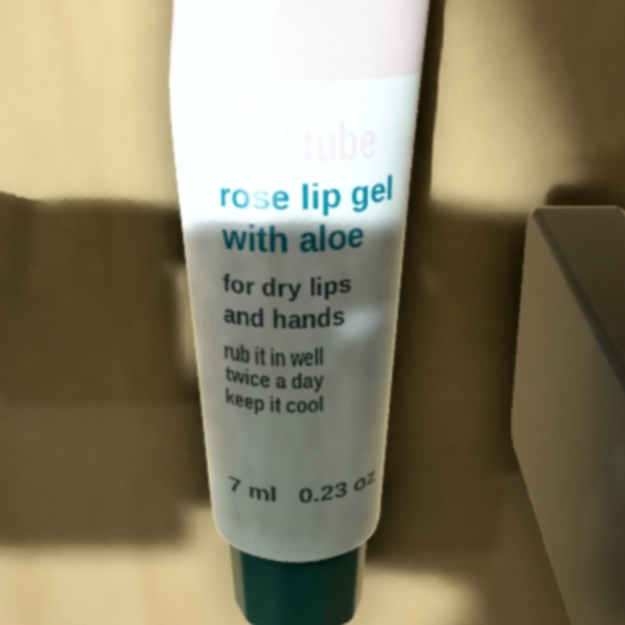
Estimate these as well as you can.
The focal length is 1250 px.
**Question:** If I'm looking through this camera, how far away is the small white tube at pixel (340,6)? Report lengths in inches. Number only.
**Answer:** 3.5

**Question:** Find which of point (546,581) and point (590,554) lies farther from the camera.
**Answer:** point (546,581)

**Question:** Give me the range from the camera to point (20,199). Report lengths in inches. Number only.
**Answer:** 4.1

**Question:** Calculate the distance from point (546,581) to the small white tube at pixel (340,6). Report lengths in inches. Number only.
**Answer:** 2.4

